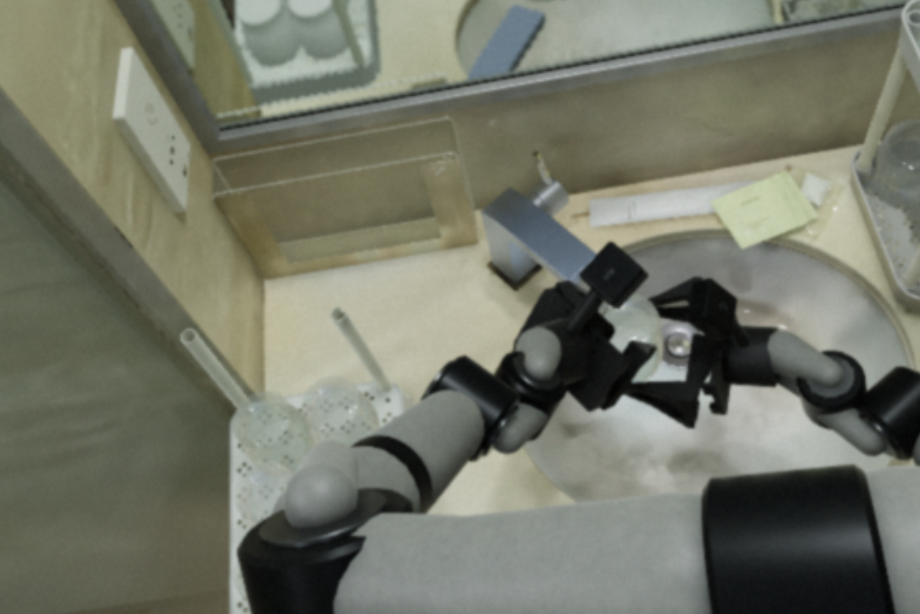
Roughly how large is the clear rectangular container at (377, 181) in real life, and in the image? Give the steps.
Actual size ≈ 27.3 cm
Edges: (227, 222), (467, 179)
Size in the image = √((467 − 227)² + (222 − 179)²) = 244 px
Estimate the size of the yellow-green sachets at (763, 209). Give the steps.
Actual size ≈ 8.5 cm
Edges: (724, 225), (792, 198)
Size in the image = √((792 − 724)² + (225 − 198)²) = 73 px
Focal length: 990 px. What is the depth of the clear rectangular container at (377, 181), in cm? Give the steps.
Depth = focal length × actual size ÷ size in the image = 990 × 27.3 ÷ 244 = 110.8 cm
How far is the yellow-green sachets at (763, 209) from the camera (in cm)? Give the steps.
Depth = focal length × actual size ÷ size in the image = 990 × 8.5 ÷ 73 = 115.3 cm
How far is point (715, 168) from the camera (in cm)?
121.5
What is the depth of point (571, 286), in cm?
91.8
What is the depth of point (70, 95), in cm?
76.5
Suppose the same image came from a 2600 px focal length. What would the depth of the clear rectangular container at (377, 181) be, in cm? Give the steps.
Depth = focal length × actual size ÷ size in the image = 2600 × 27.3 ÷ 244 = 290.9 cm
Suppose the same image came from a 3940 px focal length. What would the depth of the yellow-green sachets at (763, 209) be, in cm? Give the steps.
Depth = focal length × actual size ÷ size in the image = 3940 × 8.5 ÷ 73 = 458.8 cm
